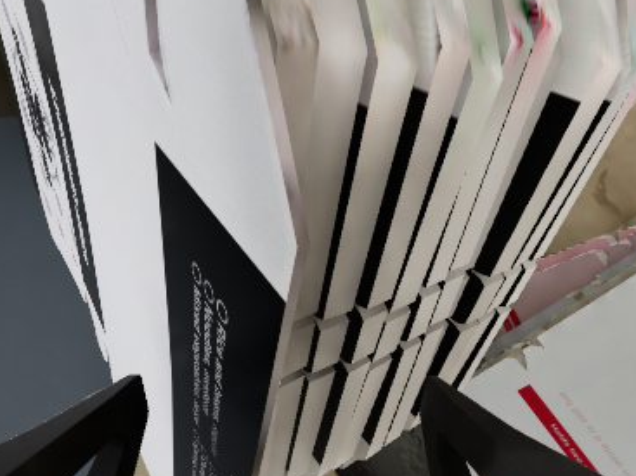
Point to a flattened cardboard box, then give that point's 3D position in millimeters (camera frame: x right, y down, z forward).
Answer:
(142,146), at (-38, -19, 98)

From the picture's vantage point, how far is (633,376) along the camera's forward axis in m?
0.53

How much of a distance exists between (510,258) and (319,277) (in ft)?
0.28

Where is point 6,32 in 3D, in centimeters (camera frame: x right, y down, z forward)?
(-17.5, -11.1, 26.2)

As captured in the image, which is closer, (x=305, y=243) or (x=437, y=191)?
(x=305, y=243)

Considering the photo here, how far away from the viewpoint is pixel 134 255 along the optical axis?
13.5cm

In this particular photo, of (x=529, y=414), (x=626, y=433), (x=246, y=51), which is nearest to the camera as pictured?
(x=246, y=51)

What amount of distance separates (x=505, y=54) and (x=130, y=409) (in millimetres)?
128

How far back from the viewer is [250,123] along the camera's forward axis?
5.6cm

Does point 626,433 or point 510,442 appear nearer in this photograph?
point 510,442

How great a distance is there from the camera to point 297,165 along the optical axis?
101 mm

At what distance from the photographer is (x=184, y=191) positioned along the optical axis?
0.08 metres

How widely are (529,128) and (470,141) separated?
36mm

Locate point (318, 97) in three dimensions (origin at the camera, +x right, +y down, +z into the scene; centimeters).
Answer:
(0.0, -2.9, 9.9)

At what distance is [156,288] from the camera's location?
0.12 m

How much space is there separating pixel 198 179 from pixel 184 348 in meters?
0.06

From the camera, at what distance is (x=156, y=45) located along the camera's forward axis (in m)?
0.08

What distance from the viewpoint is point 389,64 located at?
101 mm
